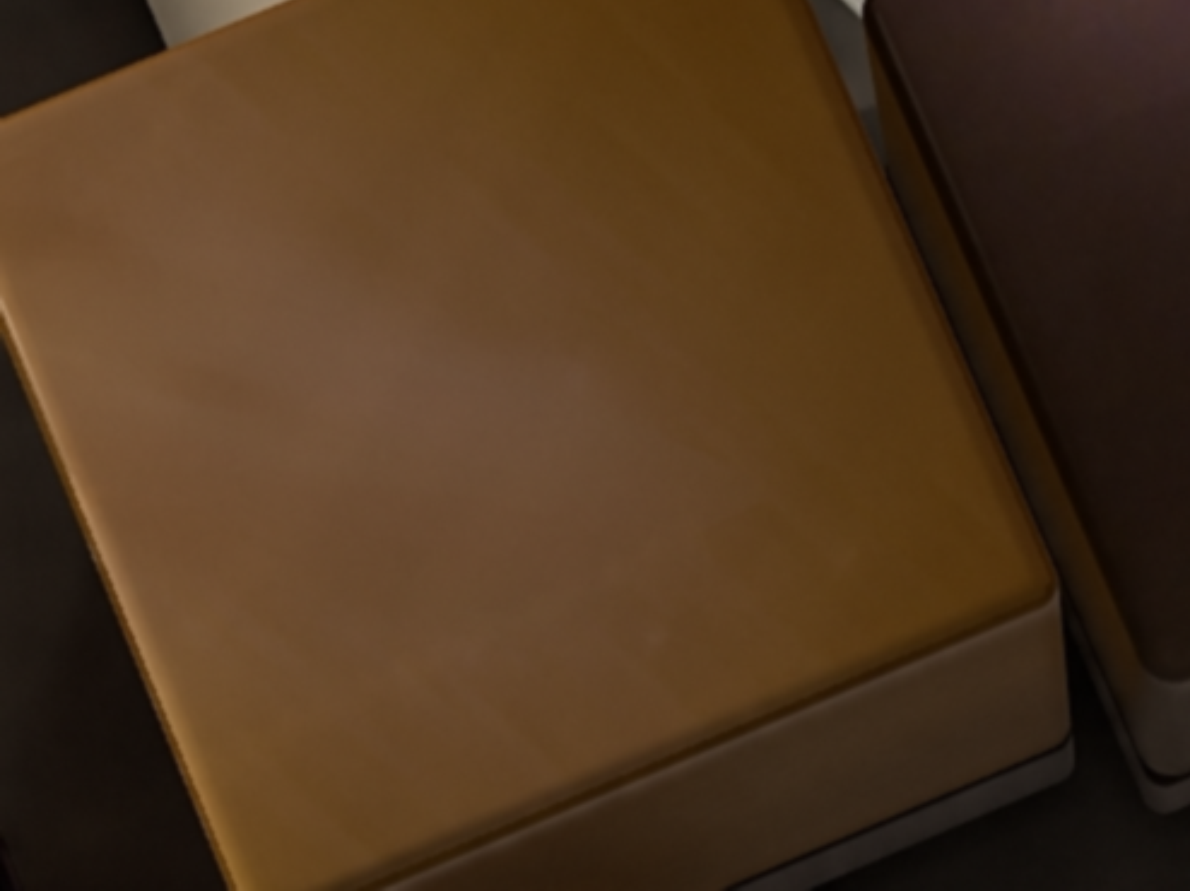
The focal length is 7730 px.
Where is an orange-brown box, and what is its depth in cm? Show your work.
Location: (357, 357)
Opposite edges: (113, 606), (925, 269)
Size in pixels = sqrt((925 - 113)**2 + (606 - 269)**2) = 879 px
Real size ~ 20.3 cm
Depth = focal length * real size / size in pixels = 7730 * 20.3 / 879 = 178.5 cm
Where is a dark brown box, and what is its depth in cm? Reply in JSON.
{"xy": [1138, 282], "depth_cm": 188.0}
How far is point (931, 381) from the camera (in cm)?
179.8
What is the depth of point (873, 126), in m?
2.184
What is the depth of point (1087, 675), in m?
2.156
